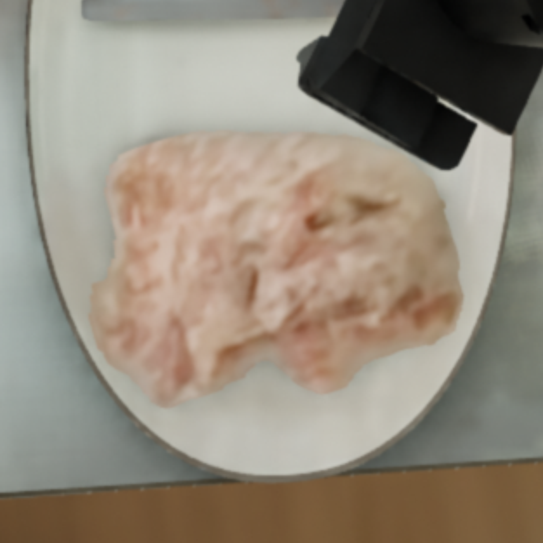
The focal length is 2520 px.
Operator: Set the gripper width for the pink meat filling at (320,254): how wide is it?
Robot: To grasp the pink meat filling at (320,254), the gripper must open about 9.7 cm.
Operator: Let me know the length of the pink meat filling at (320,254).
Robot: Physically, the pink meat filling at (320,254) is about 14.0 cm in length.
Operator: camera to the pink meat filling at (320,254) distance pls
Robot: The camera is separated from the pink meat filling at (320,254) by 100.6 cm.
